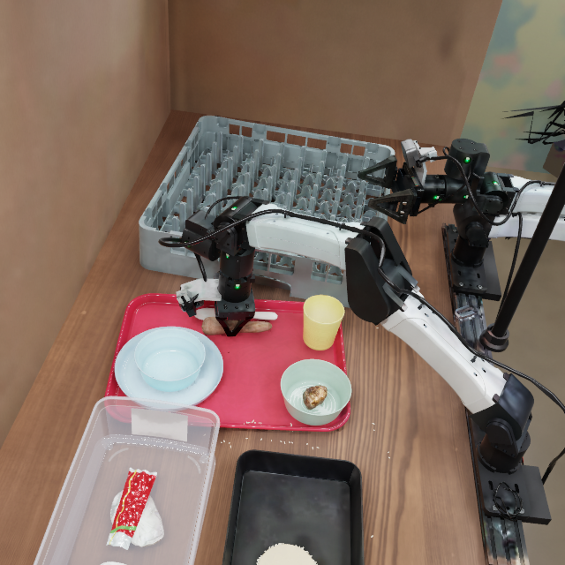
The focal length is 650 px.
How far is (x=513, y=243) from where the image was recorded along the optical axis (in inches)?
111.22

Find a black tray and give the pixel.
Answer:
[333,520]

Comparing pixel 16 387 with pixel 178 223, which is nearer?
pixel 16 387

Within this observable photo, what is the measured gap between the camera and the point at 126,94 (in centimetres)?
140.2

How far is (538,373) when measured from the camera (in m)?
2.27

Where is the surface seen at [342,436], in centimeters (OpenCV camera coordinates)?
(9.9, 25.6, 108.1)

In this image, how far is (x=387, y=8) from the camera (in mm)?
1612

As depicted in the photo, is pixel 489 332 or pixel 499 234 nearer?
pixel 489 332

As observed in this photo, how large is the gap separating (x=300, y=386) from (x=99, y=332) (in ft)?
1.27

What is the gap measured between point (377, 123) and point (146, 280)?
2.820ft

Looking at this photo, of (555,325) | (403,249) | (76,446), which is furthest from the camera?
(555,325)

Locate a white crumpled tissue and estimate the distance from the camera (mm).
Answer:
(144,535), 898 mm

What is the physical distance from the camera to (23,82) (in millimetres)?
911

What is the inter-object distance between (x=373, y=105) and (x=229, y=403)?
3.373 feet

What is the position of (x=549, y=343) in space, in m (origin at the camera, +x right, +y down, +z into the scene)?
(0.979, 0.225, 2.383)

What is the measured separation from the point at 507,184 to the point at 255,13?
2.609 feet

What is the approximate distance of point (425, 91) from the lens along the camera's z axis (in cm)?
174.3

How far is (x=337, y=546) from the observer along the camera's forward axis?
93.4 centimetres

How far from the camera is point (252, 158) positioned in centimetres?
166.6

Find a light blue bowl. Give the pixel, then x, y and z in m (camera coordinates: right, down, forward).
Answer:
(157, 362), at (-0.220, 0.141, 1.143)

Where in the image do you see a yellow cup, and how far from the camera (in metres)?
[317,337], 1.178 metres

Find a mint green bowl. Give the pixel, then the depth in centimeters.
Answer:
(303,377), 114.1 centimeters
